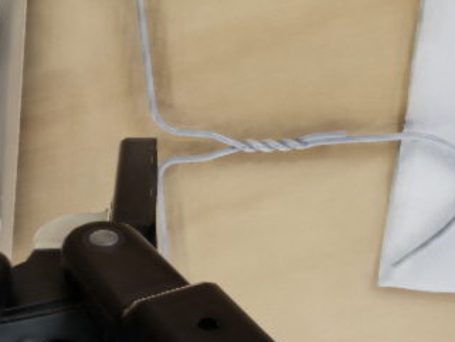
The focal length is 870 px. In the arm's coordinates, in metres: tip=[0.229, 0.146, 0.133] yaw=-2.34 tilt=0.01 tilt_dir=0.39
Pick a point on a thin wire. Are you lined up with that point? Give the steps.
Thin wire: at (343, 138)
Where the gripper would land: (253, 16)
Offset right in the picture ≈ 0.030 m
Offset up in the picture ≈ -0.040 m
Picture right, in the arm's axes = (cos(yaw), sin(yaw)) = (cos(-2.34), sin(-2.34)) = (-0.696, -0.718)
Picture up, in the arm's axes = (-sin(yaw), cos(yaw)) = (0.718, -0.696)
Move = offset right · picture right + offset up · picture up = 0.030 · (-0.696, -0.718) + (-0.040) · (0.718, -0.696) = (-0.050, 0.006) m
Target = tip + move = (0.229, 0.146) + (-0.050, 0.006) = (0.179, 0.152) m
Length of the move = √((-0.050)² + 0.006²) = 0.050 m
Lined up (within 0.02 m)? 0.050 ≥ 0.02, so no
